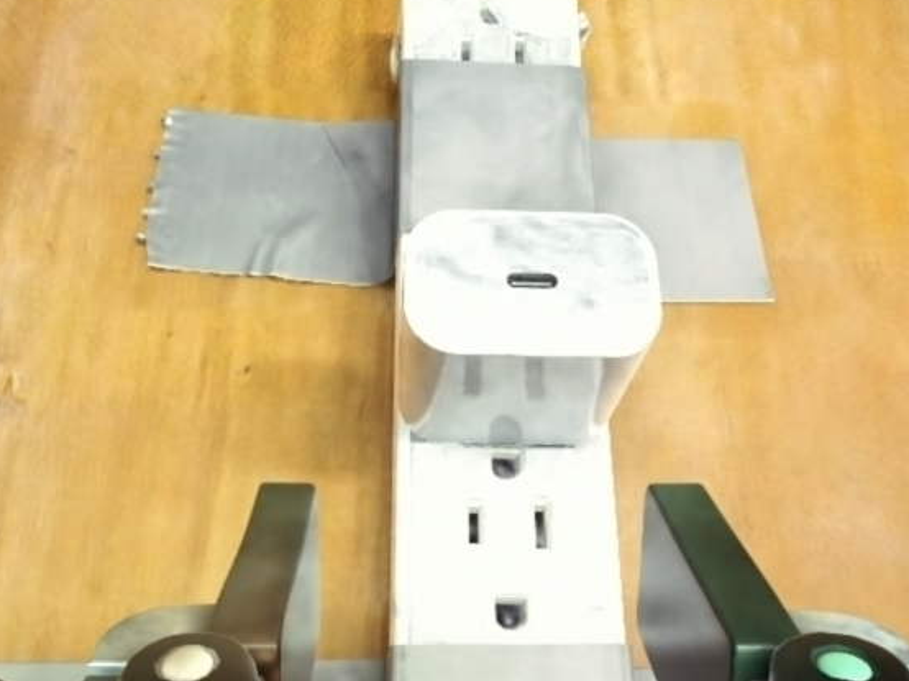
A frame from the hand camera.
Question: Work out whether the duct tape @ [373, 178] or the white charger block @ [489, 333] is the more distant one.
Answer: The duct tape.

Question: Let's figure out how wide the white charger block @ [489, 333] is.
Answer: 1.6 in.

